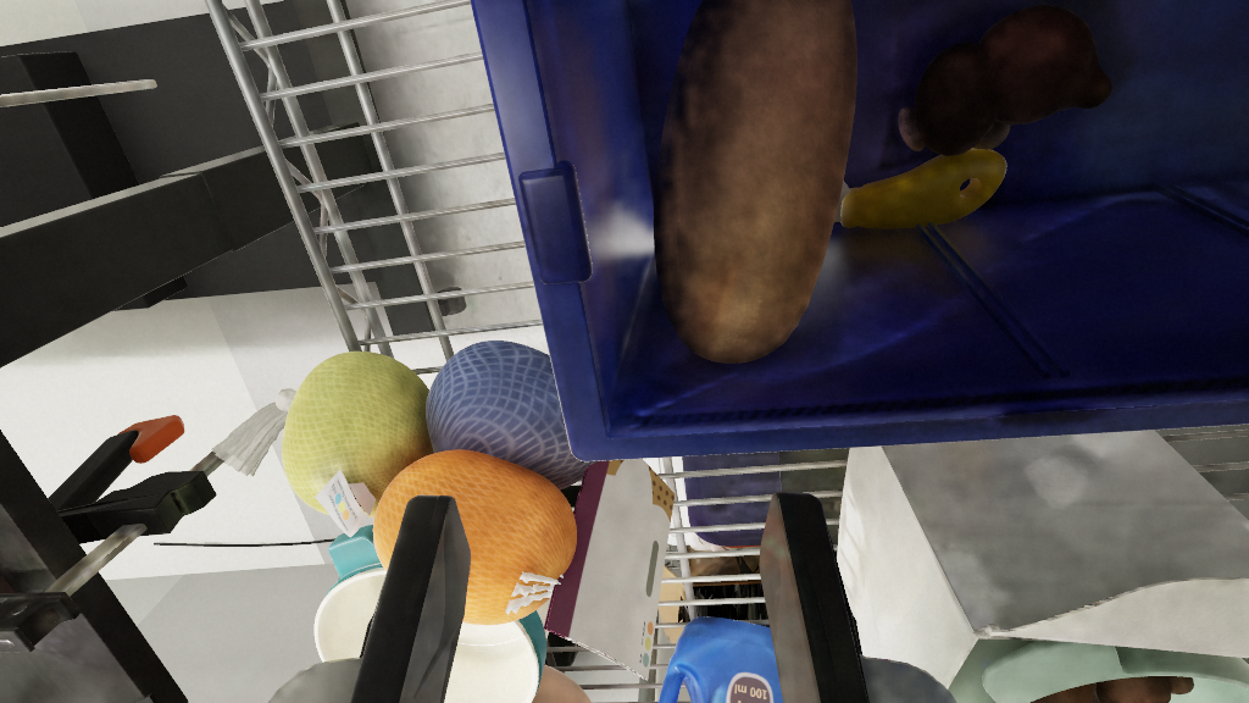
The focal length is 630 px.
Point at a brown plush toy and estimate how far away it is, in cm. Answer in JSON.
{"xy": [983, 108], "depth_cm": 21.1}
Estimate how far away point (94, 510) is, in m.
0.414
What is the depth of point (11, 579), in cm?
38.1
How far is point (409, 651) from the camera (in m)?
0.084
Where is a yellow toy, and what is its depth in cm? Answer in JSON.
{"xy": [941, 194], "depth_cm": 24.0}
